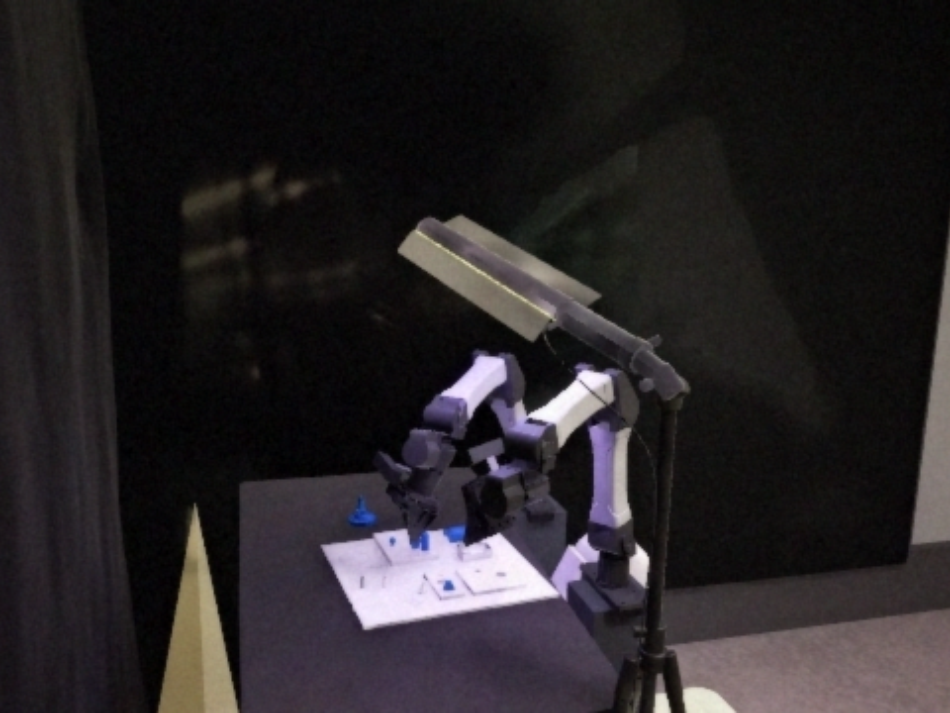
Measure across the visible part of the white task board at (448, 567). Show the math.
Real span ≈ 37.9 cm
Endpoints: (340, 586), (520, 556)
Span in pixels = √((520 - 340)² + (586 - 556)²) = 182 px
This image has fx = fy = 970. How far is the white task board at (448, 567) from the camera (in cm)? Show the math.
Depth = focal length × real span / span in pixels = 970 × 37.9 / 182 = 202.0 cm
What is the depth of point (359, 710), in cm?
149.2
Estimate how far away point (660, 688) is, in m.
3.398
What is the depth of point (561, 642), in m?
1.718
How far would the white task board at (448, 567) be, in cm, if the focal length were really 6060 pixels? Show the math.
Depth = focal length × real span / span in pixels = 6060 × 37.9 / 182 = 1261.9 cm
